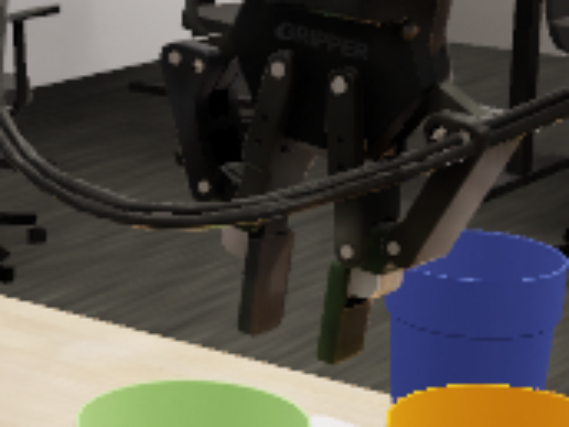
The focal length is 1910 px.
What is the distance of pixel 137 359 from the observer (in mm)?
1228

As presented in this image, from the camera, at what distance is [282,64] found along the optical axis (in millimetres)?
653

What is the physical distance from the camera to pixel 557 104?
2.055 ft

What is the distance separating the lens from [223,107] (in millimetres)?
701

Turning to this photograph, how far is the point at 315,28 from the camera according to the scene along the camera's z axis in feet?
2.133

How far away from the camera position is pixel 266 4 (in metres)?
0.660

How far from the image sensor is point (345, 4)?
61.8cm
